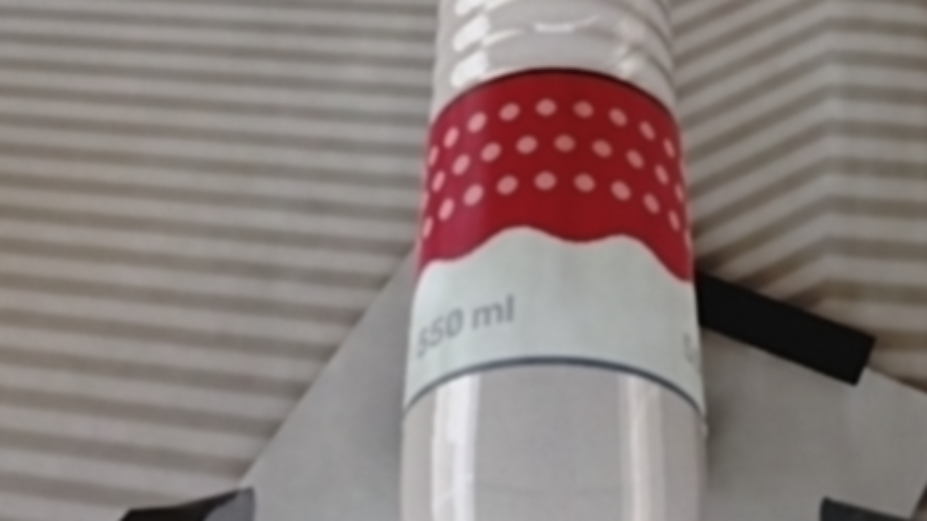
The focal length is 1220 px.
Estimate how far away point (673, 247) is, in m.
0.26
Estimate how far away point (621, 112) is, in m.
0.27
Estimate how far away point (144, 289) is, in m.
0.33
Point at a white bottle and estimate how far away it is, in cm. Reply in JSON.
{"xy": [579, 382], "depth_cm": 23.0}
